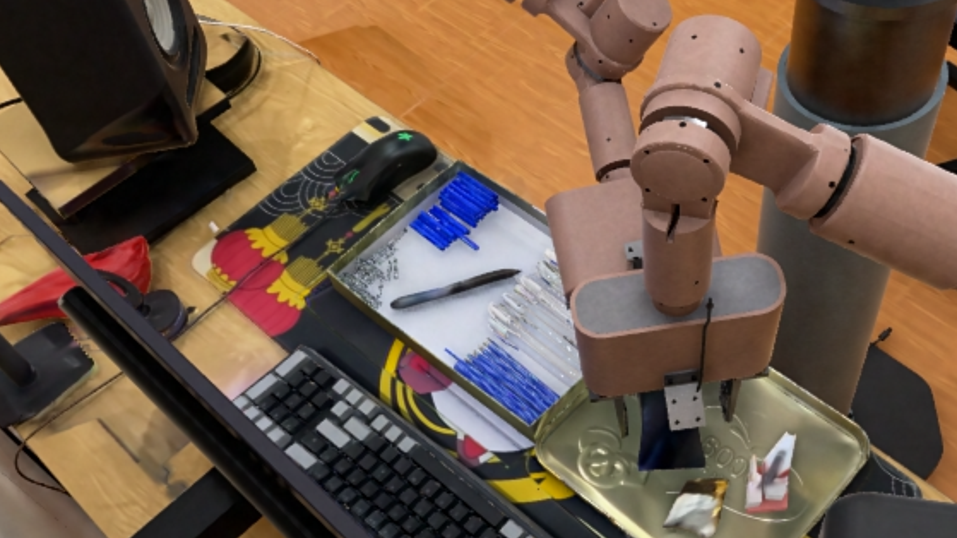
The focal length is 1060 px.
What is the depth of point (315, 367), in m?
1.090
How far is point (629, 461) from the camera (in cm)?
102.3
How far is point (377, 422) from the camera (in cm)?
104.8
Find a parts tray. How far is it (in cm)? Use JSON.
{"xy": [500, 239], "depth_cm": 118.3}
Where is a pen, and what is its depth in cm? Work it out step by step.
Position in the image: (502, 274)
Opposite edges: (390, 306), (518, 270)
Size in pixels = sqrt((518 - 390)^2 + (306 - 270)^2) = 133 px
Real size: about 14.3 cm
Depth = focal length * real size / size in pixels = 1060 * 14.3 / 133 = 114.0 cm
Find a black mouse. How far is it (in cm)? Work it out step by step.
Position in the image: (386, 165)
Opposite edges: (338, 197), (426, 137)
Size in pixels = sqrt((426 - 338)^2 + (197 - 137)^2) = 107 px
Real size: about 12.6 cm
Depth = focal length * real size / size in pixels = 1060 * 12.6 / 107 = 124.8 cm
